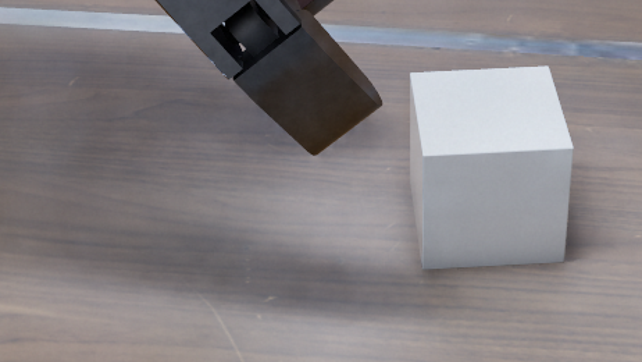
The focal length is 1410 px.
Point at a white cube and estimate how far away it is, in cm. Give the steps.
Location: (478, 174)
Edges: (487, 69), (496, 265)
Size in the image = √((496 − 487)² + (265 − 69)²) = 196 px
Physical size ≈ 9.1 cm
Depth = focal length × physical size / size in the image = 1410 × 9.1 / 196 = 65.5 cm
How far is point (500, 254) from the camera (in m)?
0.641
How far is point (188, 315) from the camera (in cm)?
62.5
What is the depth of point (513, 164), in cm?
61.3
